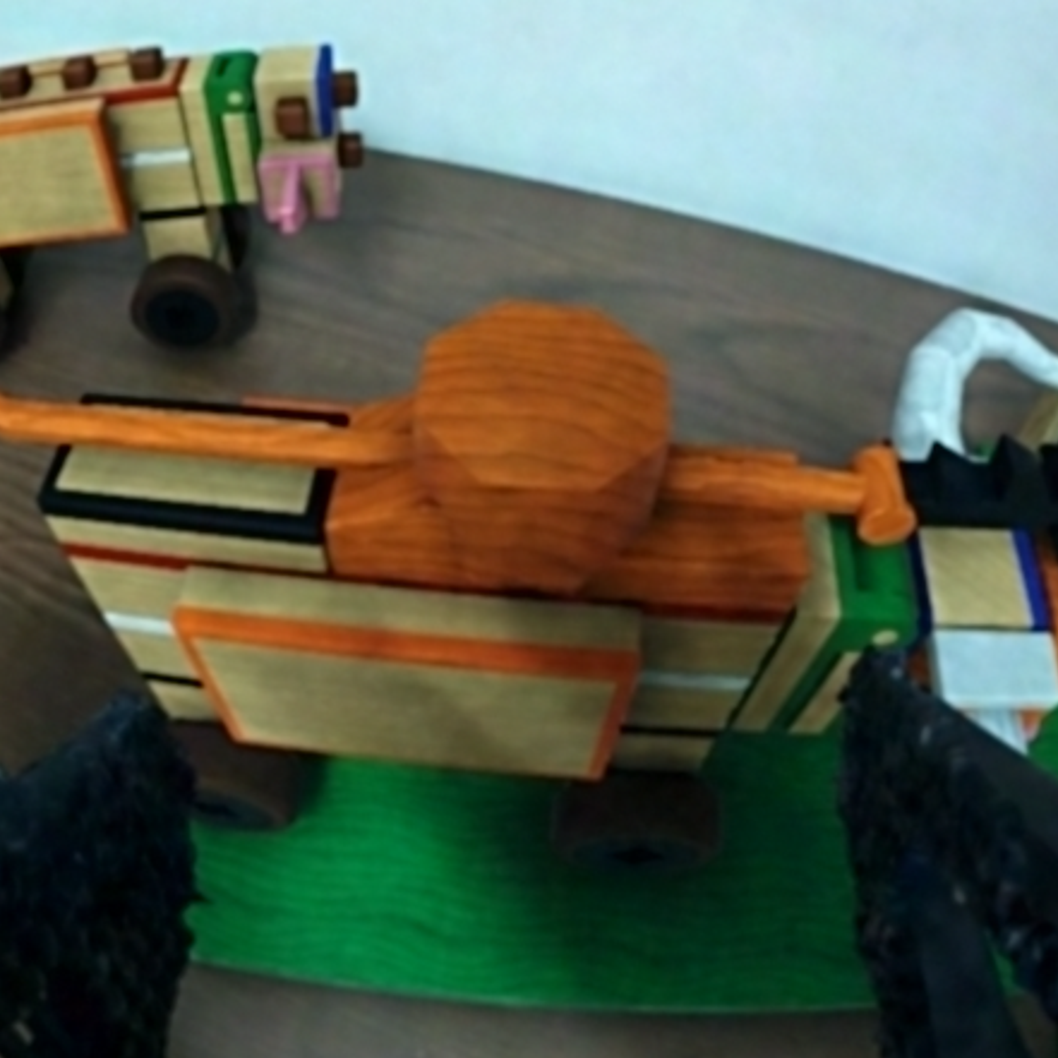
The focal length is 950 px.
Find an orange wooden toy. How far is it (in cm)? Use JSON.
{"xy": [478, 500], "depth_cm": 15.6}
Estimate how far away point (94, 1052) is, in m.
0.070
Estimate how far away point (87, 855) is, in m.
0.071
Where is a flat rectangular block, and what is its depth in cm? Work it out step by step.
Location: (353, 684)
Edge pixels: (187, 652), (630, 696)
Size in pixels = sqrt((630 - 187)^2 + (696 - 652)^2) = 445 px
Actual size ≈ 9.4 cm
Distance = focal length * actual size / size in pixels = 950 * 9.4 / 445 = 20.1 cm
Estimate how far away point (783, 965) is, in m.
0.264
